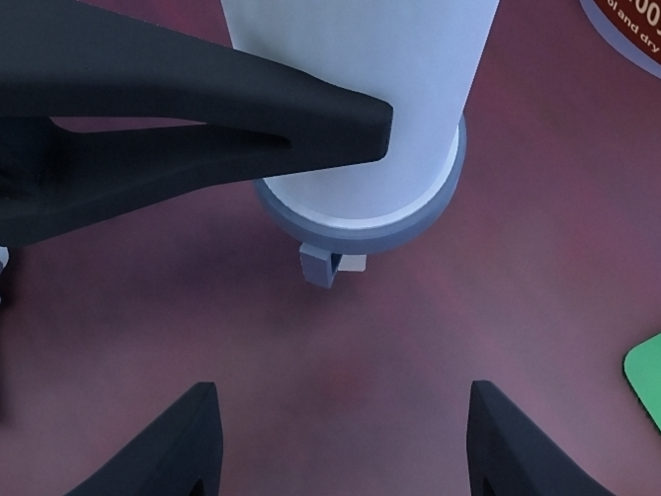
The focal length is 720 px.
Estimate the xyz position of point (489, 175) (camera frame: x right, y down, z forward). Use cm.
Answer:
(7.0, -3.2, 31.3)

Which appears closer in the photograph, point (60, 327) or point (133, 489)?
point (133, 489)

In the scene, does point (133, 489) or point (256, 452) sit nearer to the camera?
point (133, 489)

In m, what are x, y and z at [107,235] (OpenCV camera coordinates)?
(-0.095, -0.005, 0.308)

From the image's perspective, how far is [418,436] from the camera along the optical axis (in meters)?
0.281

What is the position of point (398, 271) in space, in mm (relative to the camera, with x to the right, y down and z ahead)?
(29, 10, 301)

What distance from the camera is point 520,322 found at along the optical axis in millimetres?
294

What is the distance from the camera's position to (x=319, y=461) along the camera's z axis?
279 mm

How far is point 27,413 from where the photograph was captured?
287 millimetres

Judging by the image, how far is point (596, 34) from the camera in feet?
1.094

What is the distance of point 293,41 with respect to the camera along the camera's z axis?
95mm

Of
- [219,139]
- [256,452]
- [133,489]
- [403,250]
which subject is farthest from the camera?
[403,250]

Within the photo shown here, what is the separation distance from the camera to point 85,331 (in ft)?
0.971

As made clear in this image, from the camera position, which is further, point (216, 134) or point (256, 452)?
point (256, 452)

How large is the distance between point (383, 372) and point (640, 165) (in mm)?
146

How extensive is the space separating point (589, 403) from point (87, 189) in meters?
0.226

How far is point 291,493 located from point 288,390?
0.128ft

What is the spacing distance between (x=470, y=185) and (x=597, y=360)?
0.090 metres

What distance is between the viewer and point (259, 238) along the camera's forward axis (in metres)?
0.307

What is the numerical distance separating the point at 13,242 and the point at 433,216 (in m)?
0.088

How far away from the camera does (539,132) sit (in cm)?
31.9

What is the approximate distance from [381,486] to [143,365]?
0.106 m

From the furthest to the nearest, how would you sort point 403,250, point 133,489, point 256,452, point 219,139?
point 403,250
point 256,452
point 219,139
point 133,489
